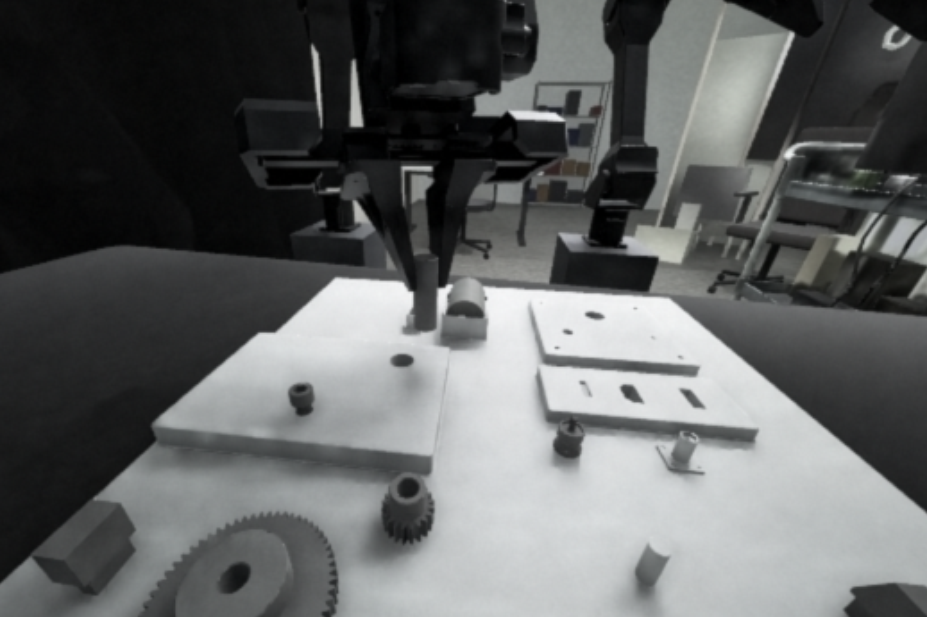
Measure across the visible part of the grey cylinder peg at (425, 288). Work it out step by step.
True size ≈ 5.1 cm
Edge pixels: (425, 254), (425, 332)
Apparent size = 332 - 254 = 78 px
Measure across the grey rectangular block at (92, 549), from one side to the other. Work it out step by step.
True size ≈ 2.7 cm
Edge pixels: (66, 520), (114, 573)
Apparent size = √((114 - 66)² + (573 - 520)²) = 72 px
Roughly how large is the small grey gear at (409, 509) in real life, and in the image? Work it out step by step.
True size ≈ 2.3 cm
Edge pixels: (381, 509), (434, 509)
Apparent size = 434 - 381 = 53 px
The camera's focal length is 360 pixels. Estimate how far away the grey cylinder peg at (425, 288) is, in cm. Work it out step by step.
Depth = focal length × true size / apparent size = 360 × 5.1 / 78 = 23.5 cm
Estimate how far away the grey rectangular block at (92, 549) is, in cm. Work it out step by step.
Depth = focal length × true size / apparent size = 360 × 2.7 / 72 = 13.5 cm
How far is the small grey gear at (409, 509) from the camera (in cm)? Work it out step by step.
Depth = focal length × true size / apparent size = 360 × 2.3 / 53 = 15.6 cm
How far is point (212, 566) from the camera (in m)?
0.12
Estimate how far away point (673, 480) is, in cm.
18.0
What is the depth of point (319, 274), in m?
0.46
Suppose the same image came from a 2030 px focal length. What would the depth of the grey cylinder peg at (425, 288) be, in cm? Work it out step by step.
Depth = focal length × true size / apparent size = 2030 × 5.1 / 78 = 132.7 cm
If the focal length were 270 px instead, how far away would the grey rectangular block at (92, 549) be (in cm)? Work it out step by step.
Depth = focal length × true size / apparent size = 270 × 2.7 / 72 = 10.1 cm
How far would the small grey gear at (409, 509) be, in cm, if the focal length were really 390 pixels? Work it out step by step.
Depth = focal length × true size / apparent size = 390 × 2.3 / 53 = 16.9 cm
